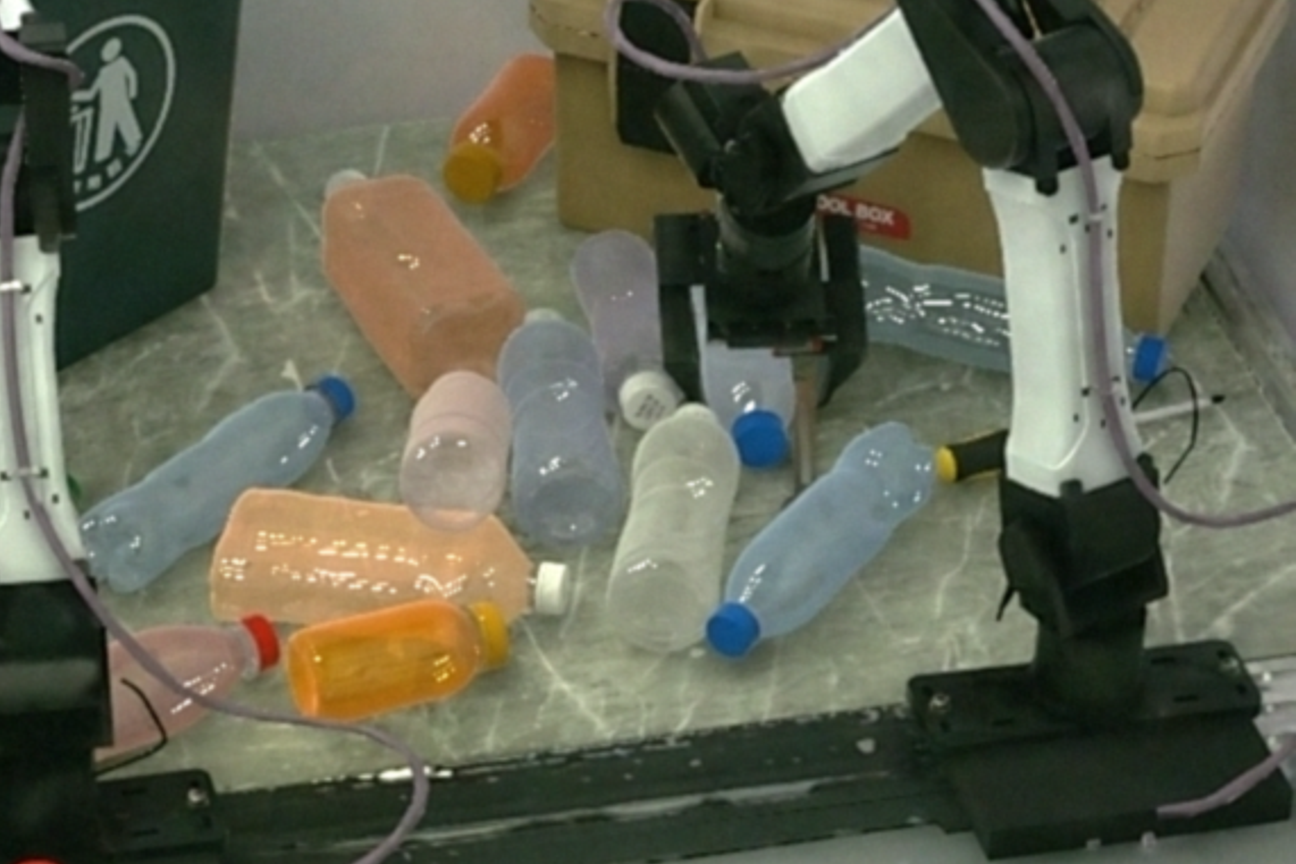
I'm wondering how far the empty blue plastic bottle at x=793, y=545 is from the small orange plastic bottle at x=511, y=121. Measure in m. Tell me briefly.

approx 0.52 m

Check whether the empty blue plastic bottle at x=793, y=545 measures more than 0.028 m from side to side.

Yes

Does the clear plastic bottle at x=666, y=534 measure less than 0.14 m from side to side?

Yes

